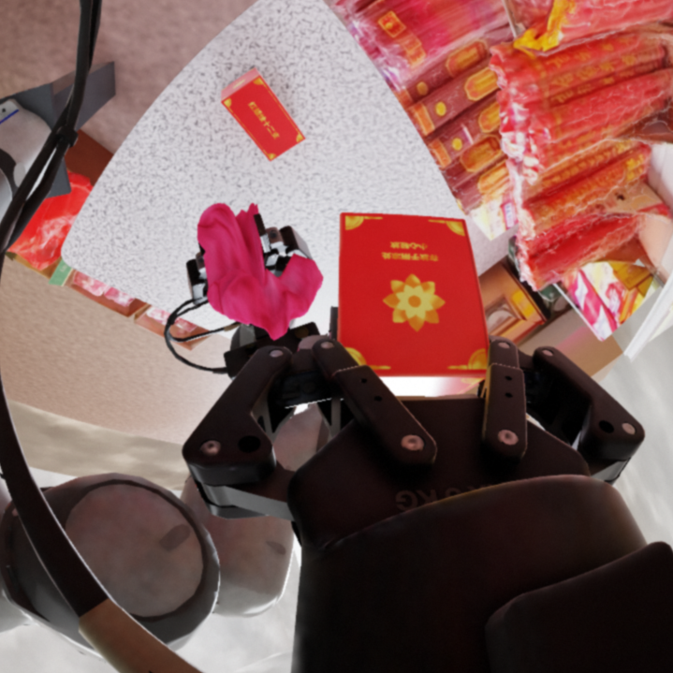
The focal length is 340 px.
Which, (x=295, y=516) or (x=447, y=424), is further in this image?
(x=447, y=424)

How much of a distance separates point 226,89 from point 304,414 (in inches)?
17.80

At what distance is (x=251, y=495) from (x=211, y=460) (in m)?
0.013

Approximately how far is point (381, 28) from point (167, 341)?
0.819 m

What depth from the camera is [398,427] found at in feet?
0.262

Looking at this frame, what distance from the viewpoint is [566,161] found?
0.577 metres

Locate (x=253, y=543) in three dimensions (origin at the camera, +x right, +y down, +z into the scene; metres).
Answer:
(-0.059, 0.149, 0.206)

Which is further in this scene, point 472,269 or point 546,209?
point 546,209

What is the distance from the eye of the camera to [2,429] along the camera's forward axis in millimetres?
33

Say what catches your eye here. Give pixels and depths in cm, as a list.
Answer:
- red box (279, 131): 40.5 cm
- pink cloth (228, 296): 20.9 cm
- red incense packs (573, 33): 25.3 cm

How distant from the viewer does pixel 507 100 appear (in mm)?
409

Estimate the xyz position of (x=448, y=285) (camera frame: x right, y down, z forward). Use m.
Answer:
(0.048, -0.022, 0.138)

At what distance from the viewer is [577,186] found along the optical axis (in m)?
0.608

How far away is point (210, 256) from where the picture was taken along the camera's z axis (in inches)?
9.50

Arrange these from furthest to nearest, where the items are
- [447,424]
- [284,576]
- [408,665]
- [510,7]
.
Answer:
1. [510,7]
2. [284,576]
3. [447,424]
4. [408,665]

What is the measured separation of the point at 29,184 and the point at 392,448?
0.132m

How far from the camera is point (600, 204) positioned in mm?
677

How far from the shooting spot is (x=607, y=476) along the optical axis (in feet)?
0.257
